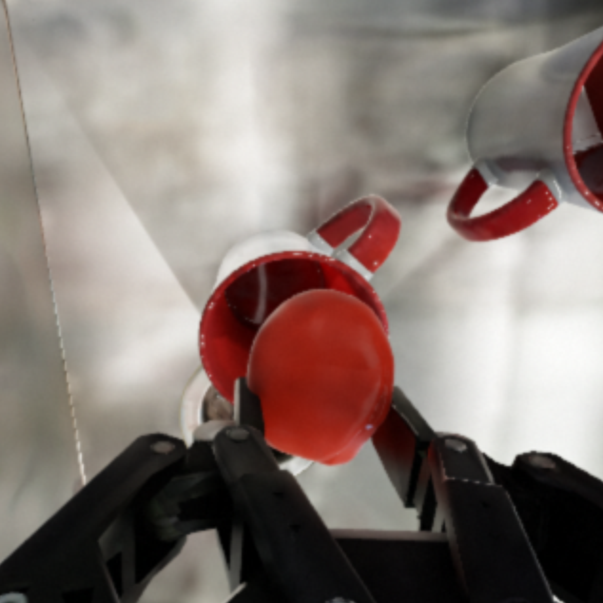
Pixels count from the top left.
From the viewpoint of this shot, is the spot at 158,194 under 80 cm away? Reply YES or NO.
YES
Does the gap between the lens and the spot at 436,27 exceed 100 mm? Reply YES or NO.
YES
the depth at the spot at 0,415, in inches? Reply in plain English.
The depth of the spot at 0,415 is 9.2 in.
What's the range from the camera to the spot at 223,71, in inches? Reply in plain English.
The spot at 223,71 lies at roughly 11.6 in from the camera.
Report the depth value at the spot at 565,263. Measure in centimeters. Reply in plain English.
The camera is separated from the spot at 565,263 by 36.1 cm.
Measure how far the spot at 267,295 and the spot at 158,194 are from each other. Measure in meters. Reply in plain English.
A string stretched from the spot at 267,295 to the spot at 158,194 would measure 0.098 m.
